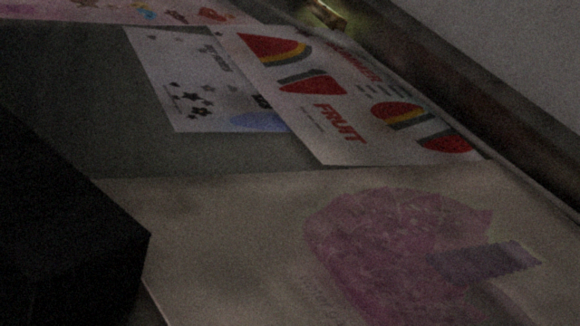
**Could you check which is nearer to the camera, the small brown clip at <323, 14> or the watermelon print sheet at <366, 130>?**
the watermelon print sheet

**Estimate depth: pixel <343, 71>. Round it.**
~22 inches

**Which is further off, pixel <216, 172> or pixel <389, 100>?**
pixel <389, 100>

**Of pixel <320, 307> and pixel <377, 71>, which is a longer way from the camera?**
pixel <377, 71>

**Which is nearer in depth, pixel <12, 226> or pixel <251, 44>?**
pixel <12, 226>

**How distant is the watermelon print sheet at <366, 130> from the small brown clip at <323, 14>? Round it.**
~8 inches

